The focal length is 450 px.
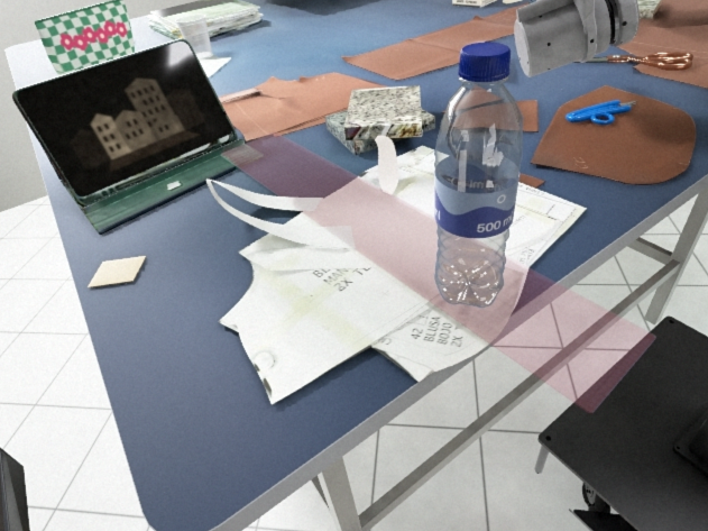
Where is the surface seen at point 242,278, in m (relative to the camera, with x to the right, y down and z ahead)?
(-0.118, 0.014, 0.488)

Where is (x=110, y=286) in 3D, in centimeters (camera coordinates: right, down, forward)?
(-26.6, 2.3, 50.2)

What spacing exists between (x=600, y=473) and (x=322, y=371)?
885mm

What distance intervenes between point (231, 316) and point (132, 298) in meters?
0.124

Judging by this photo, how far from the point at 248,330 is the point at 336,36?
99.6cm

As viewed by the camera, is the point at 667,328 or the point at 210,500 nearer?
the point at 210,500

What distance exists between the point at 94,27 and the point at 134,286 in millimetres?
885

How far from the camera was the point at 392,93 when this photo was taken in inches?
28.40

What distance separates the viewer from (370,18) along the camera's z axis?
1.274m

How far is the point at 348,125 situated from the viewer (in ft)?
2.130

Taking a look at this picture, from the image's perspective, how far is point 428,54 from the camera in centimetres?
97.0

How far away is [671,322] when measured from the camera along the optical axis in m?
1.239

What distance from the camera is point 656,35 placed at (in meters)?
0.917

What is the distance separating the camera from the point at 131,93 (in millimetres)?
651

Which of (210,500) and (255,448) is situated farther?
(255,448)

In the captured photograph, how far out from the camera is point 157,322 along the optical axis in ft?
1.486
